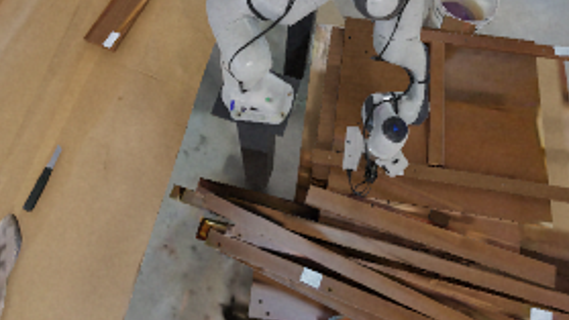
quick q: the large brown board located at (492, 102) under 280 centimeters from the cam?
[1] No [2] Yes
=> 2
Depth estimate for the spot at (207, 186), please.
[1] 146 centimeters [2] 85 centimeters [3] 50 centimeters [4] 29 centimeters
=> 1
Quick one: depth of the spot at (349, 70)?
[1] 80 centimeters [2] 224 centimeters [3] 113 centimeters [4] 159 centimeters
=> 4
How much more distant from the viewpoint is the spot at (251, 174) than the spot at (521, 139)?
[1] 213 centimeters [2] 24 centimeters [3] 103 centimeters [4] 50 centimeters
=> 4
